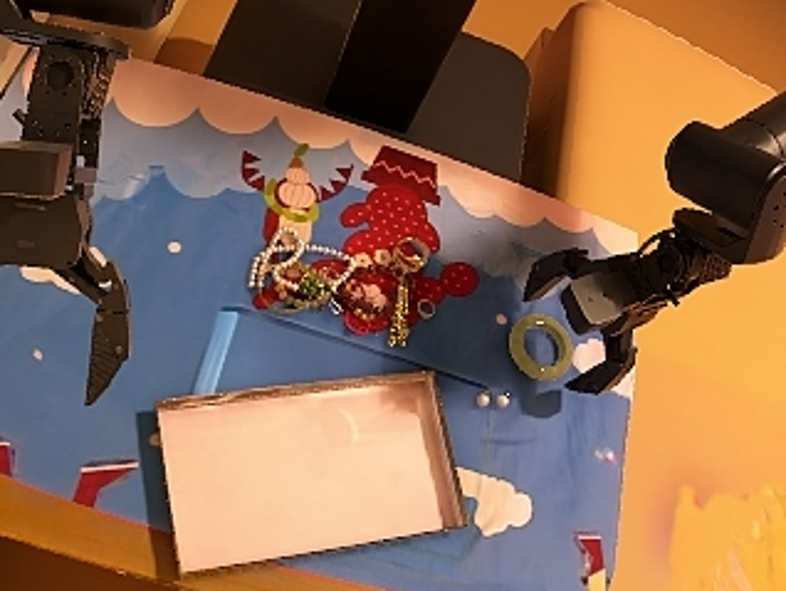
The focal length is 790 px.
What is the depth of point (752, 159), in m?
0.624
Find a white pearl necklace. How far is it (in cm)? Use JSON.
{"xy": [305, 288], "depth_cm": 83.5}
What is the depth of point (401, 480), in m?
0.833
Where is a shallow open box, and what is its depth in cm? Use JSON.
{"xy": [295, 463], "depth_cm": 80.3}
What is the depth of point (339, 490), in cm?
80.9
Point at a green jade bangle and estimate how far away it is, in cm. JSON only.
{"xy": [530, 369], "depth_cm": 90.8}
